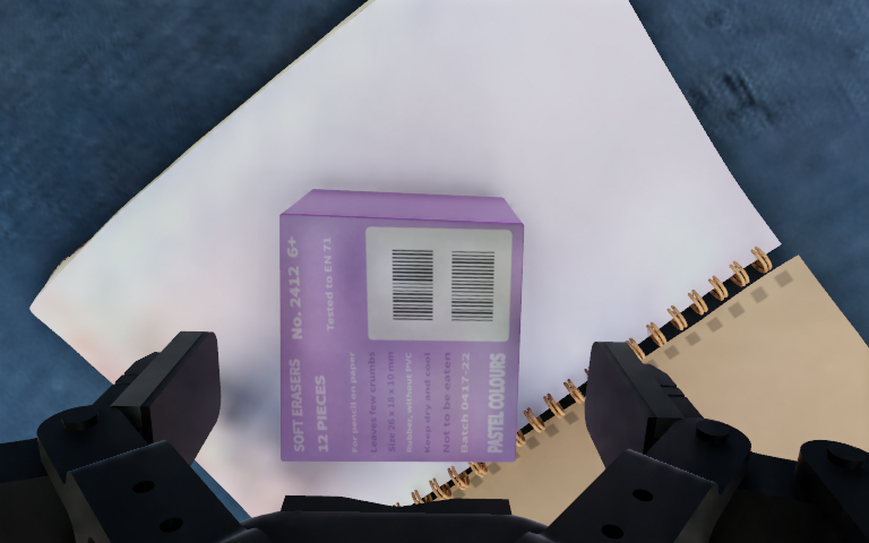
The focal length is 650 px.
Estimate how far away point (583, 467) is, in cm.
23.4
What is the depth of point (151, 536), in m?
0.070
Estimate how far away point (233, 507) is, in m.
0.248
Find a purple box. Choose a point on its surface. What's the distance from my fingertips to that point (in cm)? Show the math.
Where the fingertips would meet: pixel (405, 363), depth ~ 15.5 cm
Purple box: pixel (384, 308), depth ~ 16.3 cm
Forward = object depth - fingertip depth = 16.3 - 15.5 = 0.8 cm
Right of the fingertips ~ -0.6 cm
Down from the fingertips ~ -1.3 cm
Straight-line distance = sqrt(forward**2 + right**2 + down**2) = sqrt(0.8**2 + (-0.6)**2 + (-1.3)**2) = 1.6 cm
